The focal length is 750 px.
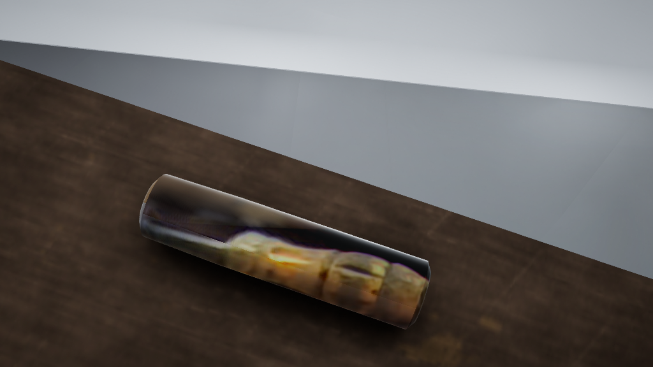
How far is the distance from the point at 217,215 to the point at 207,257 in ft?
0.079

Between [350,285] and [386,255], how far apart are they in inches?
0.94

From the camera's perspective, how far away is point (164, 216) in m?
0.375

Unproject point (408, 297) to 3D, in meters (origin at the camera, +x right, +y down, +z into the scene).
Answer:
(0.040, 0.056, 0.365)

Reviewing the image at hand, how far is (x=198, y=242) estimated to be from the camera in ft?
1.231

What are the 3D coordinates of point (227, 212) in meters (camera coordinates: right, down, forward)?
(-0.049, 0.015, 0.375)

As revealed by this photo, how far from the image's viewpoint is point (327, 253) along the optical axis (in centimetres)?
36.9

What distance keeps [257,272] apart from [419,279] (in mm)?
81

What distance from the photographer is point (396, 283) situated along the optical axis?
1.201ft

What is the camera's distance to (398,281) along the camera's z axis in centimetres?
36.6

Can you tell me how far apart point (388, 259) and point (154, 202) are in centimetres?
12.1

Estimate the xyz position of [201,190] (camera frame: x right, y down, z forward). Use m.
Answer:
(-0.064, 0.003, 0.384)

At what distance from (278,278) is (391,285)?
0.187ft

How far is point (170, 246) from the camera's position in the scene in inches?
15.25

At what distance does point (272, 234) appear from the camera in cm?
37.2

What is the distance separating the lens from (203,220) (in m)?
0.373

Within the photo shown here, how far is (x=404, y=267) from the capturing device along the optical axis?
1.215 feet
